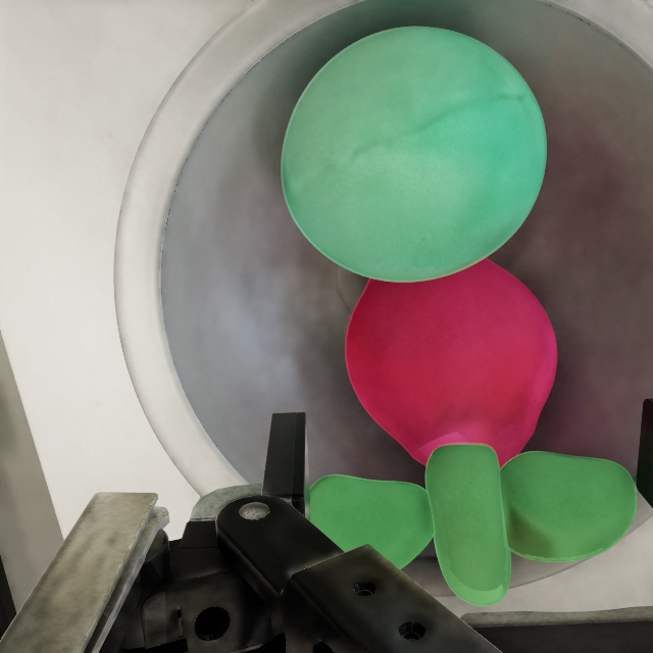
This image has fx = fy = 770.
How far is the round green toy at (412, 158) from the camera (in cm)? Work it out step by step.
True size ≈ 6.3 cm
Edge pixels: (355, 273), (473, 37)
Size in pixels = √((473 - 355)² + (273 - 37)²) = 264 px
Distance from the camera = focal length · true size / size in pixels = 770 · 6.3 / 264 = 18.4 cm
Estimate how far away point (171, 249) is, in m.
0.197
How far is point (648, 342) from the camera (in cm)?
22.1
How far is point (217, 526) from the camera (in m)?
0.113
